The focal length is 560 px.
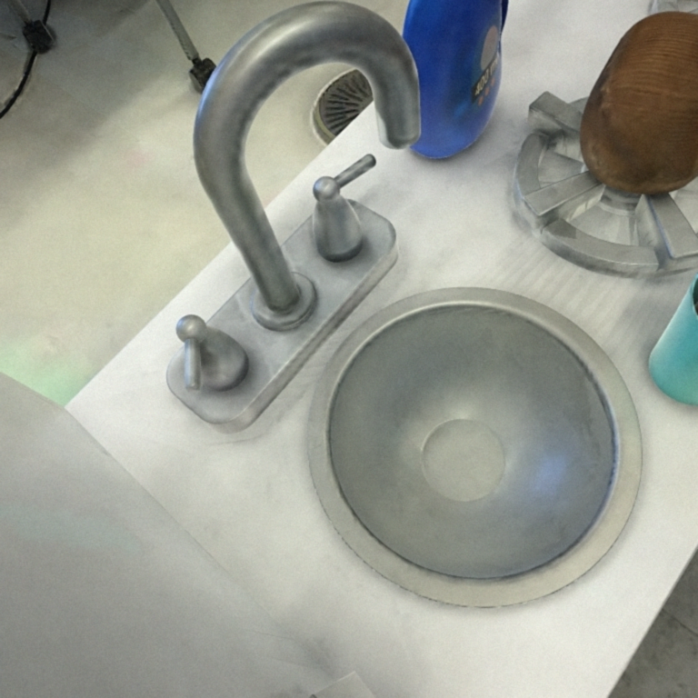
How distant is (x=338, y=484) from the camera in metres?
0.281

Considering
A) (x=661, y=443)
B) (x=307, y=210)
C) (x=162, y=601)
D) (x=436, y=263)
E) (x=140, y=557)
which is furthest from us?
(x=307, y=210)

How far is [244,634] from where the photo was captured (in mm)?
202

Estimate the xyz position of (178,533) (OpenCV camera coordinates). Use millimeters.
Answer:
(-80, 87, 265)

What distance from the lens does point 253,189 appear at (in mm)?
232

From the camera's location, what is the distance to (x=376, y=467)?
1.073 feet

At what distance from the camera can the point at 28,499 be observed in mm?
157

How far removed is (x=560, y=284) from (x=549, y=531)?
0.438ft

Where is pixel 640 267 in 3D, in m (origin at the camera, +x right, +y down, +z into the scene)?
(0.156, -0.044, 0.300)

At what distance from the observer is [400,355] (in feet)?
1.100

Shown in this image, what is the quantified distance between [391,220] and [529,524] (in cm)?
19.5

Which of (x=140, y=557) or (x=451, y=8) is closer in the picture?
(x=140, y=557)

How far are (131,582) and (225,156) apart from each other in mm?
147

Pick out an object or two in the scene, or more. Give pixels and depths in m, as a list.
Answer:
- tap spout (343, 42): 0.194 m
- tap knob (343, 246): 0.310 m
- sink bowl (415, 433): 0.348 m

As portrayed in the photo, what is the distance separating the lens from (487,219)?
340mm

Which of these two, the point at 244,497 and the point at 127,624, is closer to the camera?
the point at 127,624

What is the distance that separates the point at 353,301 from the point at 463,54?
0.143 metres

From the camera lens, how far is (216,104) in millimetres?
194
